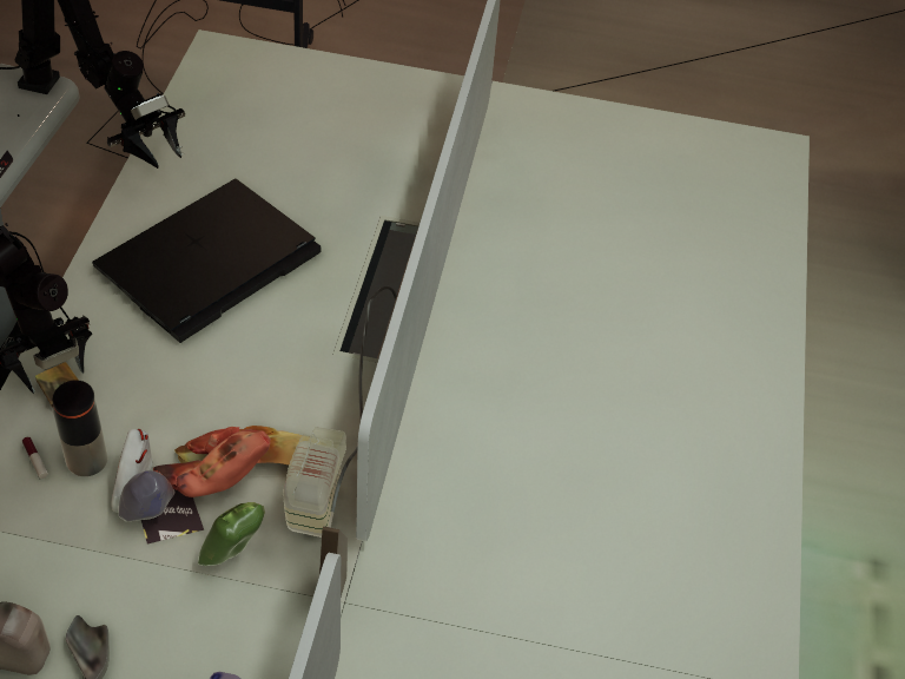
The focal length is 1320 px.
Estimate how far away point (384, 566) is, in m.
2.154
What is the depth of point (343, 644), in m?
2.057
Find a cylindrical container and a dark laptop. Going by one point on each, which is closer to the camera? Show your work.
Cylindrical container: at (72, 395), depth ~ 211.9 cm
Dark laptop: at (245, 244), depth ~ 257.8 cm
Compare the depths: 211.9 < 257.8
Closer: cylindrical container
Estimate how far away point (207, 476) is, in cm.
213.4
